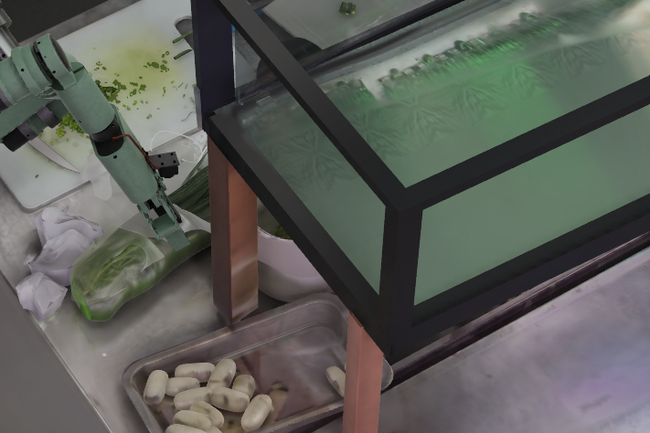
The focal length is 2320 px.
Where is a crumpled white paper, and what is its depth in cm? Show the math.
Position in the image: (45, 269)
Edges: (21, 305), (75, 215)
Size in pixels = √((75 - 21)² + (305 - 215)²) = 105 px
True size ≈ 14.3 cm
Distance from the camera = focal length · true size / size in pixels = 2320 · 14.3 / 105 = 316.0 cm
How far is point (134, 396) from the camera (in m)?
3.021
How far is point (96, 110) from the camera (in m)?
2.824
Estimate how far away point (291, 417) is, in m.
2.947
